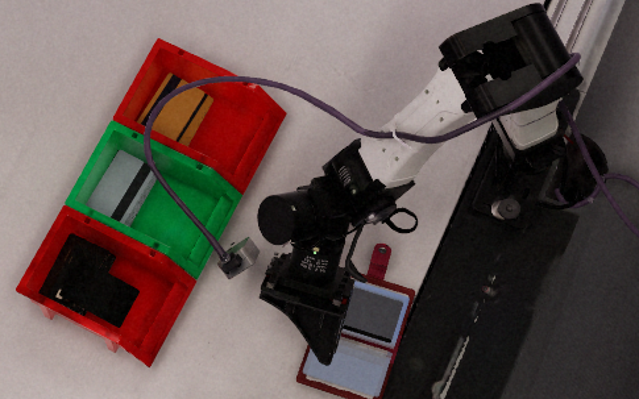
> Checking: how far is the red bin at (137, 261) from the green bin at (156, 216)? Reply in plain English.
In the real scene, the red bin at (137, 261) and the green bin at (156, 216) are separated by 0.2 feet, point to point.
> Tell me the distance from the camera to the black credit card at (57, 279). Reply in plain English.
Measured from the camera, the black credit card at (57, 279) is 7.1 feet away.
> Give me the depth of the green bin at (156, 216). Reply in plain English.
The camera sees the green bin at (156, 216) at a depth of 7.2 feet.
> I want to know how far the red bin at (137, 261) is from the camera. Reply in plain English.
From the lens, the red bin at (137, 261) is about 7.1 feet away.
> How far is the point at (385, 90) from where the picture was taken? Reply in plain English.
The point at (385, 90) is at a depth of 7.4 feet.
